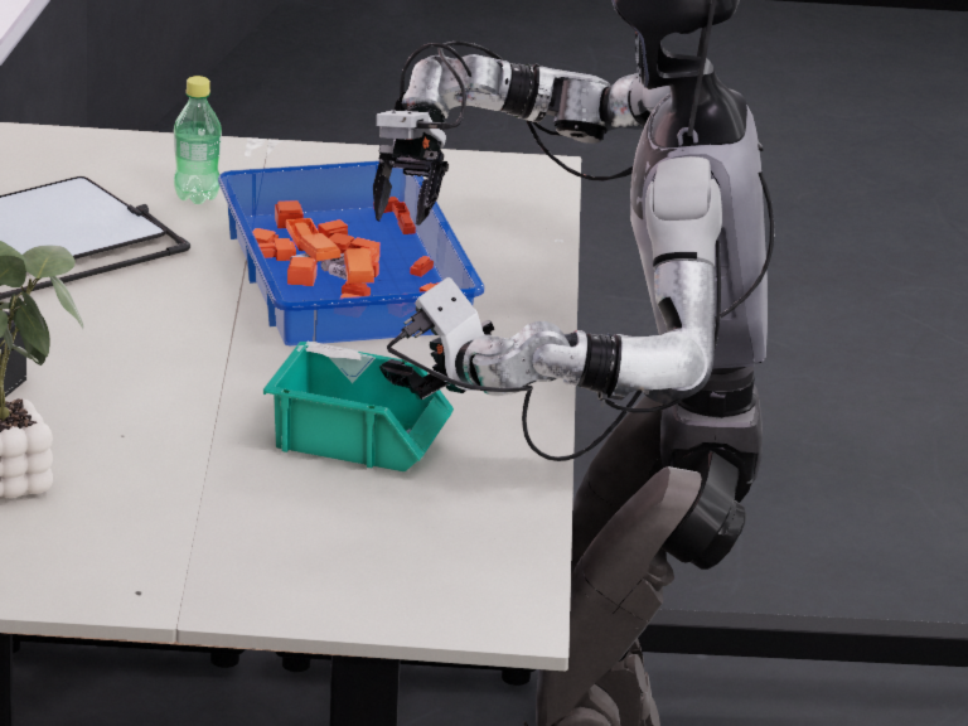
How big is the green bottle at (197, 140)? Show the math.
Real size ≈ 13.7 cm
Edges: (197, 97), (197, 203)
Apparent size = 203 - 97 = 106 px
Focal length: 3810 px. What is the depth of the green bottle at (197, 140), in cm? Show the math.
Distance = focal length × real size / apparent size = 3810 × 13.7 / 106 = 492.4 cm
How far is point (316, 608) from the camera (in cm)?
390.6
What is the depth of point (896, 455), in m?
5.86
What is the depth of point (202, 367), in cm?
436.0
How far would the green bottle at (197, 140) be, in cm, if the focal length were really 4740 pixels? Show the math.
Distance = focal length × real size / apparent size = 4740 × 13.7 / 106 = 612.6 cm
